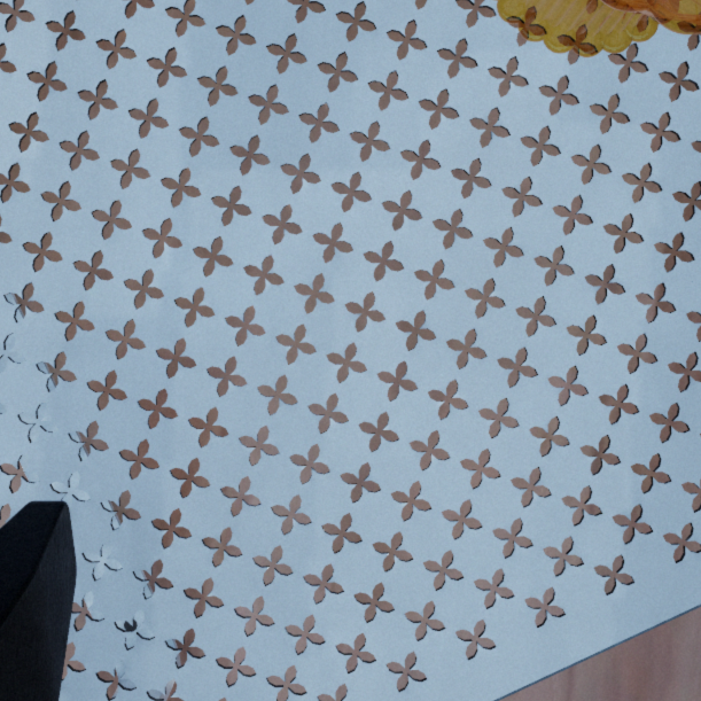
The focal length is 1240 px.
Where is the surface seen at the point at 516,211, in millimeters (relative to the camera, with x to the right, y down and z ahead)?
(47, -39, 347)

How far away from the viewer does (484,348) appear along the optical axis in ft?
0.694

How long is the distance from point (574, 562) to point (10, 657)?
0.870 ft

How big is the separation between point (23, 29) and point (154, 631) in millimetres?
105

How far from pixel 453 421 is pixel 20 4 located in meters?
0.203

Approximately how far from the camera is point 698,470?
213 millimetres

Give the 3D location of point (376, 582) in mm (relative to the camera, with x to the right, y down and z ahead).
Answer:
(4, 39, 212)

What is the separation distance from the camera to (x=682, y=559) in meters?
0.213

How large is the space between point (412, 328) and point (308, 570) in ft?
0.473

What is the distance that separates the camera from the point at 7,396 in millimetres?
210

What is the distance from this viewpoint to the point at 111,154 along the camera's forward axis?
20.9cm

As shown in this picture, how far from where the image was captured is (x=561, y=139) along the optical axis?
21.1 cm

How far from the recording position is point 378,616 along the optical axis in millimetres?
212

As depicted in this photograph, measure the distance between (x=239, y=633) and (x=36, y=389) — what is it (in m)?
0.054

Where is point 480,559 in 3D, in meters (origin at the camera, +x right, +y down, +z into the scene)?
(0.022, 0.035, 0.212)

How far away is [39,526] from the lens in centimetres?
11.5

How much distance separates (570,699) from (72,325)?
0.174m

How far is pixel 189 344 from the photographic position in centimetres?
21.0
